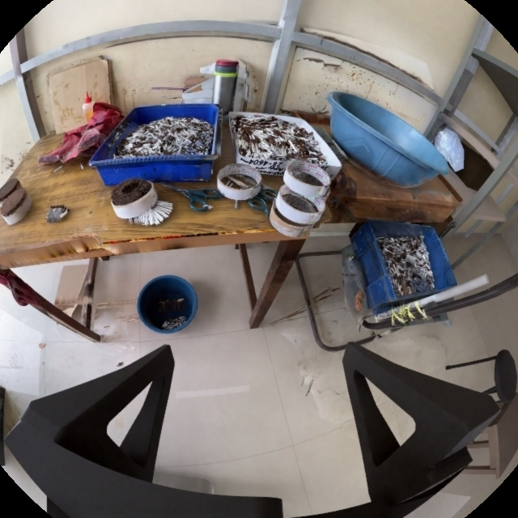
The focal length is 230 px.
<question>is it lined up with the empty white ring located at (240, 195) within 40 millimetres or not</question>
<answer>nope</answer>
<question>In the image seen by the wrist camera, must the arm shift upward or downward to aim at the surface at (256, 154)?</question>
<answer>From the wrist cam's viewpoint, getting the tool on the surface at (256, 154) means going up.</answer>
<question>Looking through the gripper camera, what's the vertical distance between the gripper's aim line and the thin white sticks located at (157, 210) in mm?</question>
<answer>The TCP, moving up or down in the tool frame to center on the thin white sticks located at (157, 210), needs to go 40 millimetres up.</answer>
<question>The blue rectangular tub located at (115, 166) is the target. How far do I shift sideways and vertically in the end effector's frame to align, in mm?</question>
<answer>The alignment correction needed for the blue rectangular tub located at (115, 166) in the gripper's own frame is 269 millimetres to the left and 129 millimetres up.</answer>
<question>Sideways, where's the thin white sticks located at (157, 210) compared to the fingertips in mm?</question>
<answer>In the left-right direction, the thin white sticks located at (157, 210) are displaced from the claw by 170 millimetres to the left.</answer>
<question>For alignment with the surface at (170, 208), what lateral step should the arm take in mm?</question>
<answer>Centering the tool tip on the surface at (170, 208) calls for a sideways translation of 150 millimetres to the left.</answer>
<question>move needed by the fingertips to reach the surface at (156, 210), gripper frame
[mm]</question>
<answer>Getting the fingertips onto the surface at (156, 210) requires moving 169 millimetres to the left, 39 millimetres up and 277 millimetres forward.</answer>
